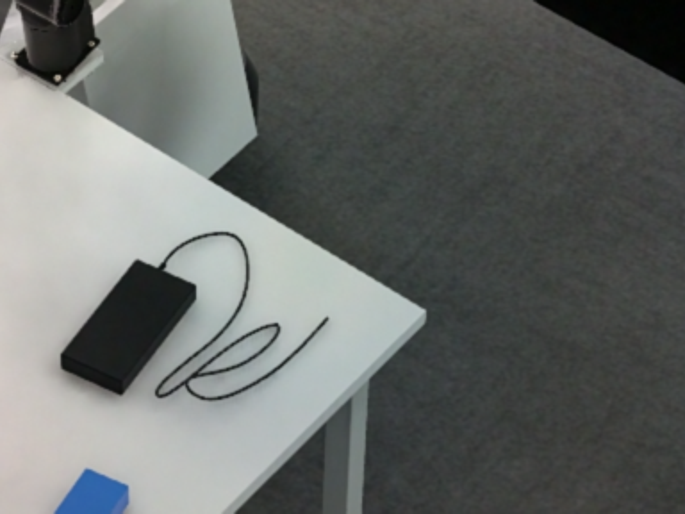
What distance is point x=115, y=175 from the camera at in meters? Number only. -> 4.69
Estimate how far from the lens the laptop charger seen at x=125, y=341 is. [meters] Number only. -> 4.46
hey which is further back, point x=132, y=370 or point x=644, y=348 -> point x=644, y=348
